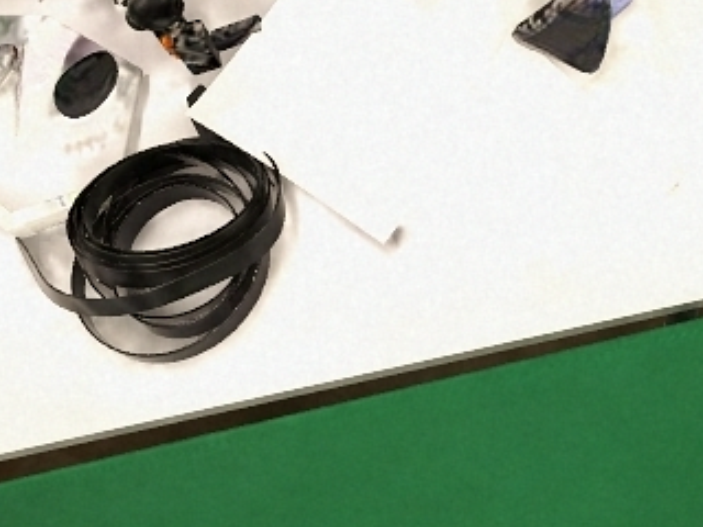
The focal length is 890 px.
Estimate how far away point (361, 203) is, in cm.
91.1
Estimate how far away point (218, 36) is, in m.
0.99
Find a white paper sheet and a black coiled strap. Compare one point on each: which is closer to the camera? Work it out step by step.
White paper sheet: pixel (341, 82), depth ≈ 96.5 cm
Black coiled strap: pixel (113, 258), depth ≈ 83.2 cm
Compare the depths: 83.2 < 96.5
Closer to the camera: black coiled strap
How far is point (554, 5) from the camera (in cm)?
97.3
